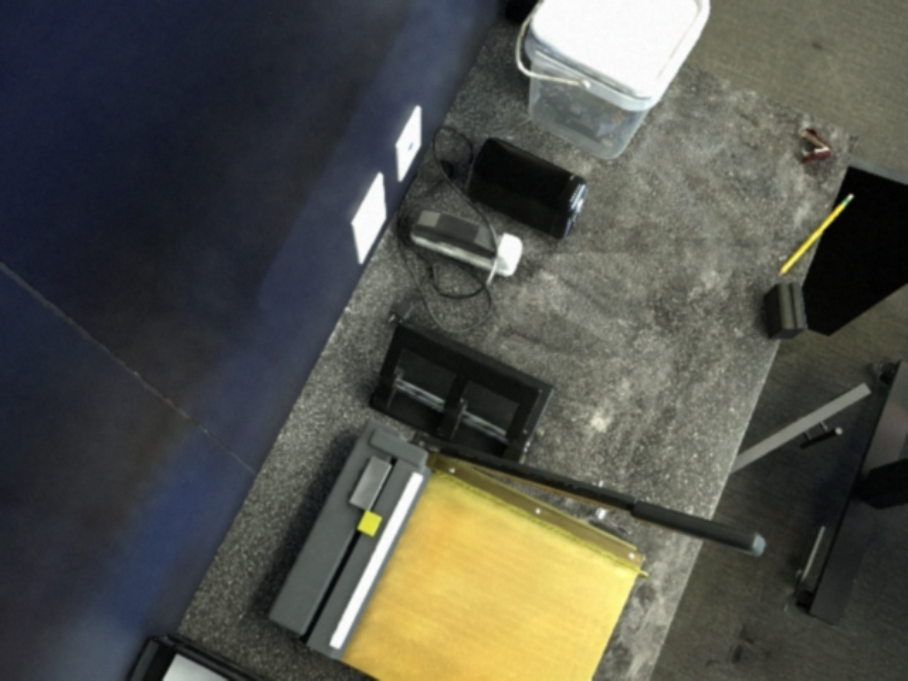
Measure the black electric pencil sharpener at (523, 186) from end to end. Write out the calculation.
True size ≈ 17.5 cm
Opposite edges: (472, 163), (580, 213)
Apparent size = √((580 − 472)² + (213 − 163)²) = 119 px
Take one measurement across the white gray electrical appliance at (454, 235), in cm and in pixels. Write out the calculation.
True size ≈ 12.9 cm
Opposite edges: (414, 220), (494, 250)
Apparent size = √((494 − 414)² + (250 − 220)²) = 85 px
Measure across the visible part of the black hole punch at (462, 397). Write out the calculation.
True size ≈ 25.2 cm
Opposite edges: (384, 360), (541, 435)
Apparent size = √((541 − 384)² + (435 − 360)²) = 174 px
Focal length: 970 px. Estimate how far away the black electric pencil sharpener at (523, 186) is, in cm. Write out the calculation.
Depth = focal length × true size / apparent size = 970 × 17.5 / 119 = 142.6 cm
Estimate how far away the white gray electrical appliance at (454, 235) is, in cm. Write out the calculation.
Depth = focal length × true size / apparent size = 970 × 12.9 / 85 = 147.2 cm
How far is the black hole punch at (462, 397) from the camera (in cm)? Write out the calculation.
Depth = focal length × true size / apparent size = 970 × 25.2 / 174 = 140.5 cm
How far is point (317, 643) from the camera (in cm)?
125.5
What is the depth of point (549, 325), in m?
1.456
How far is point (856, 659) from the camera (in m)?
2.158
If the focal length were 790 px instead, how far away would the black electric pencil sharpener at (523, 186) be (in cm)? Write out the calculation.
Depth = focal length × true size / apparent size = 790 × 17.5 / 119 = 116.2 cm
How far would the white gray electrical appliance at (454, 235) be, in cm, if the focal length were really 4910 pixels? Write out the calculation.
Depth = focal length × true size / apparent size = 4910 × 12.9 / 85 = 745.2 cm
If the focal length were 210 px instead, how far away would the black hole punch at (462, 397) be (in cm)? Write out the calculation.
Depth = focal length × true size / apparent size = 210 × 25.2 / 174 = 30.4 cm
